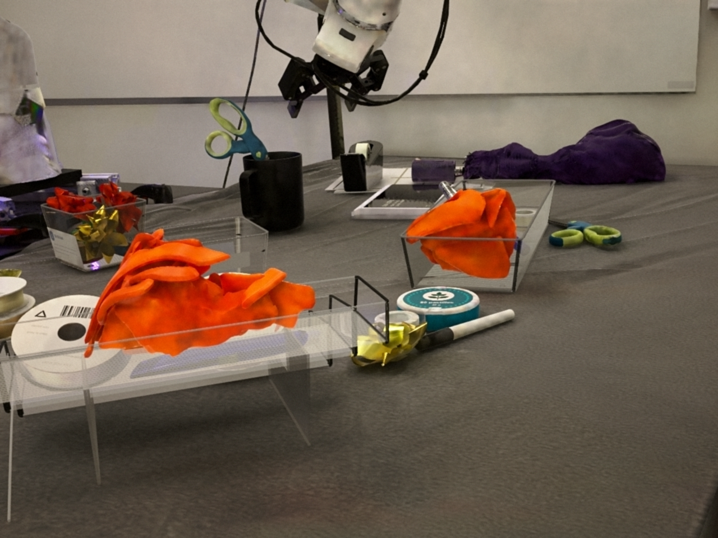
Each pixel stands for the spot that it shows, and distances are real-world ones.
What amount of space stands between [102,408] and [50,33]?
1872mm

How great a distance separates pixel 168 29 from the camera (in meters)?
2.122

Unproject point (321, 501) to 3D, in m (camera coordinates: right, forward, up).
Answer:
(-0.023, 0.545, -0.141)

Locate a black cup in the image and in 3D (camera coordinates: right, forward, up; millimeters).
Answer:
(272, 207), at (-118, 1231, 85)

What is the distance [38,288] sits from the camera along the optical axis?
3.420 feet

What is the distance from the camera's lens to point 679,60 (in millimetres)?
1572

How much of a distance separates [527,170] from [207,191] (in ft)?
1.825

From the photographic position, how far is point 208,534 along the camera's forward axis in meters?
0.517

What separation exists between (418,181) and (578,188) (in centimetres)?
26.7

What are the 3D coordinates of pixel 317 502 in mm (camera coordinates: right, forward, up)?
(-25, 544, -142)

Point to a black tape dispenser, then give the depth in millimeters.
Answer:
(368, 172), 1501 millimeters

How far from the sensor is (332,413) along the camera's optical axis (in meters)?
0.667

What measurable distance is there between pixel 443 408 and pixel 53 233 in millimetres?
656

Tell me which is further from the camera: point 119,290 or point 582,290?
point 582,290

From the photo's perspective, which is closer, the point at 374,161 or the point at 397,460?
the point at 397,460

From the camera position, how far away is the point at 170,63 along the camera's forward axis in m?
2.144

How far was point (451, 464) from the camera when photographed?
58.2cm

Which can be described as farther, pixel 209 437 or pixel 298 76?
pixel 298 76

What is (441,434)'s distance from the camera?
2.050 feet
